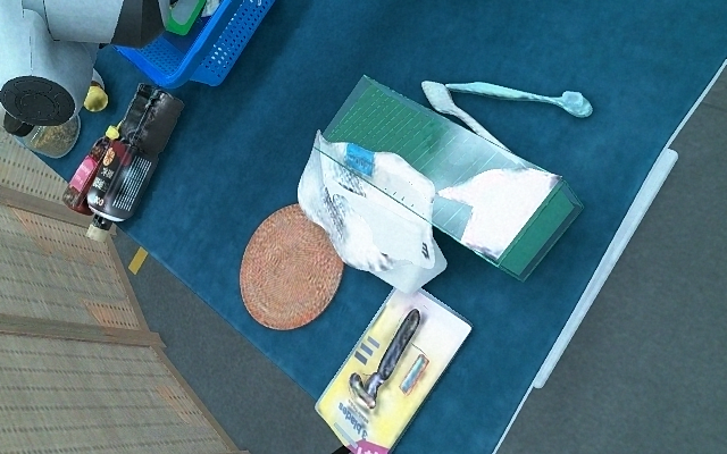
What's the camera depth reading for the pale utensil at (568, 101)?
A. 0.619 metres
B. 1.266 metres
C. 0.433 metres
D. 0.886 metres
A. 0.619 metres
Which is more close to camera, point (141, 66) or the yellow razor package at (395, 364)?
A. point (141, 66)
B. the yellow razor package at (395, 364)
B. the yellow razor package at (395, 364)
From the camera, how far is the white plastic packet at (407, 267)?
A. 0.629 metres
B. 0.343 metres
A. 0.629 metres
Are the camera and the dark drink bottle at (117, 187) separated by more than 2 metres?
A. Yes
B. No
B. No
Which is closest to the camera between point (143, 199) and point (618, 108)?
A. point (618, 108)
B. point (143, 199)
A. point (618, 108)
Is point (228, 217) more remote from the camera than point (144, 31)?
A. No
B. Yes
B. Yes
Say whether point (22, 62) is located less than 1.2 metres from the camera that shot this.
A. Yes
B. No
A. Yes
